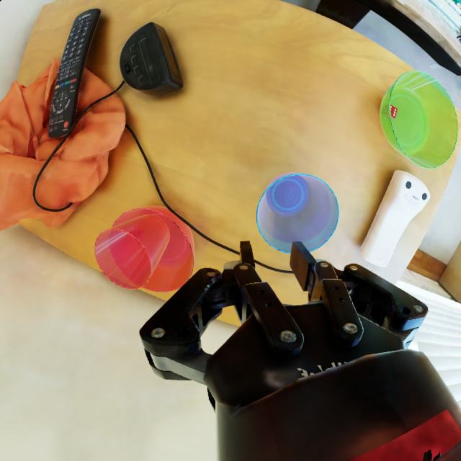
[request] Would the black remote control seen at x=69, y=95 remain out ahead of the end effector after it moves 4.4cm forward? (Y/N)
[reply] Y
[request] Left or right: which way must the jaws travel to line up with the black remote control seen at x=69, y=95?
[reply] left
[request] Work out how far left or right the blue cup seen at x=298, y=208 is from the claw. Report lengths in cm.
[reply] right by 5.8cm
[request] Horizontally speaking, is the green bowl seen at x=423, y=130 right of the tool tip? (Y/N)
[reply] Y
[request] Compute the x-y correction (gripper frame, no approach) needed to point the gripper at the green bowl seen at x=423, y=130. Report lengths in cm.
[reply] right by 23.9cm, up by 13.3cm
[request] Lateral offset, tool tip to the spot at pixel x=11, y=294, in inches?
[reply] left by 15.6in
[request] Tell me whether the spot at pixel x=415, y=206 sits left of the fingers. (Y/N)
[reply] N
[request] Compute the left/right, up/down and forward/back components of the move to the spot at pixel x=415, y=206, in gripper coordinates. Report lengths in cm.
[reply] right by 20.7cm, up by 2.8cm, forward by 5.6cm
